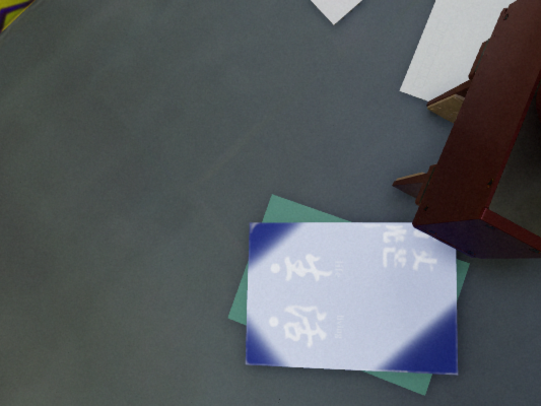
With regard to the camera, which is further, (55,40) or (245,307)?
(55,40)

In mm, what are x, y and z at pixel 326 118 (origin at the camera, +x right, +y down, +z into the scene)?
(40, -60, 539)

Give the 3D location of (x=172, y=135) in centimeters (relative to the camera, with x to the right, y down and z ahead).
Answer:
(-7.3, -5.0, 56.1)

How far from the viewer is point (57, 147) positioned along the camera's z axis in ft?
1.895

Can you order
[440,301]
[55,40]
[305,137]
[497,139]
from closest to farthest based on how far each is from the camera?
[497,139] → [440,301] → [305,137] → [55,40]

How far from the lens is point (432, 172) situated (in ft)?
1.421

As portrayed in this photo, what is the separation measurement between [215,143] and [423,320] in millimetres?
192

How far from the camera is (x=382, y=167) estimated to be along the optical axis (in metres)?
0.527

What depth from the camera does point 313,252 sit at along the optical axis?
1.724 feet

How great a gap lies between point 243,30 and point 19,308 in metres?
0.265

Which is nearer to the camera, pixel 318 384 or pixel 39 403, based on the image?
pixel 318 384

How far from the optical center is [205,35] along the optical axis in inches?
22.26

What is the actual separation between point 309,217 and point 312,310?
0.064 metres

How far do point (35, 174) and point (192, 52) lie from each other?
15.2 cm

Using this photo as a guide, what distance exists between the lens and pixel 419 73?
1.734 ft

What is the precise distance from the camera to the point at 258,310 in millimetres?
527

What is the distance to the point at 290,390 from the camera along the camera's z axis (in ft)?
1.707
